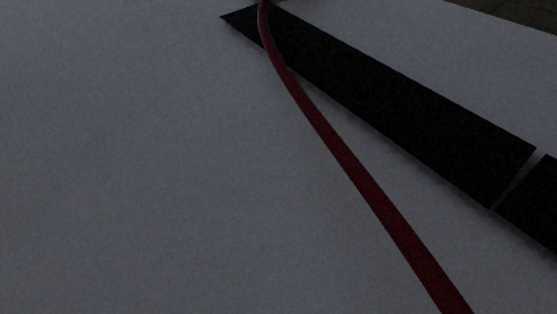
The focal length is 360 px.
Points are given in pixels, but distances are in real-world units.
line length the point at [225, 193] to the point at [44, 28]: 0.088 m
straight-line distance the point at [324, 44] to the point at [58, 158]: 0.063 m
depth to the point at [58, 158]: 0.062 m
